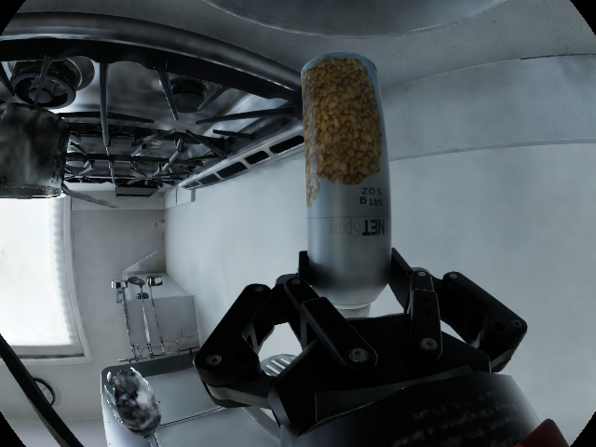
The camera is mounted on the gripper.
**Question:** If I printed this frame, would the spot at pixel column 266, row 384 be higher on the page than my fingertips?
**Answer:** no

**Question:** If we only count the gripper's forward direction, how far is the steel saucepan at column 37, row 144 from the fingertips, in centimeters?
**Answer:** approximately 1.6 centimeters

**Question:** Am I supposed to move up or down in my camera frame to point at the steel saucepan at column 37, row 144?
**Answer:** up

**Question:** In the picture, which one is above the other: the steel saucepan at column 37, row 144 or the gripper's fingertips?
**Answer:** the steel saucepan at column 37, row 144

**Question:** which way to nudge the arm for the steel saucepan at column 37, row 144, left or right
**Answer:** left

